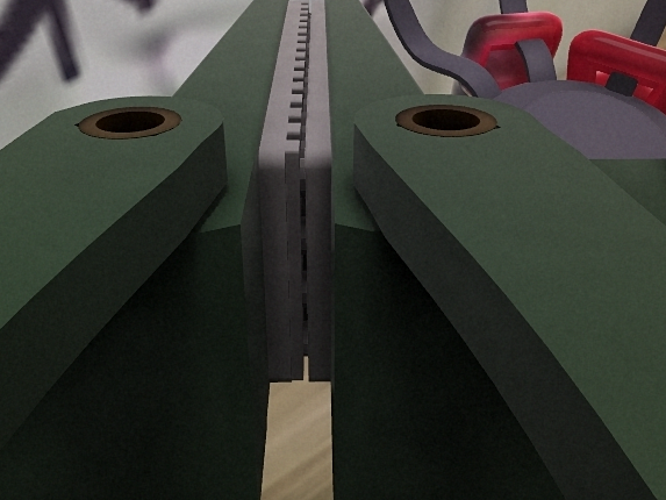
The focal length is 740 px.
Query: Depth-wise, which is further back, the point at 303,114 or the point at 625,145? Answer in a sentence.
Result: That would be the point at 625,145.
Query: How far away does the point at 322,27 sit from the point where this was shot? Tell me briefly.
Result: Somewhere near 9.6 centimeters.
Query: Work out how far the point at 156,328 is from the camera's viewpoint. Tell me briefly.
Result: 4.5 centimeters or so.
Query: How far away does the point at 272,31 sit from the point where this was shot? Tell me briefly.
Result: About 8.9 centimeters from the camera.
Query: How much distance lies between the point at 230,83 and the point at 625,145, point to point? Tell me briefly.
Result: About 10.0 centimeters, straight-line.
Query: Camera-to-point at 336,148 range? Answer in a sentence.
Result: It's roughly 5.4 centimeters from the lens.
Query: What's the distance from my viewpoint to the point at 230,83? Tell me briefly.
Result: Close to 6.9 centimeters.
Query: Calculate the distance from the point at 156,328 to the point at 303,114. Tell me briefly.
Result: Around 3.1 centimeters, point to point.
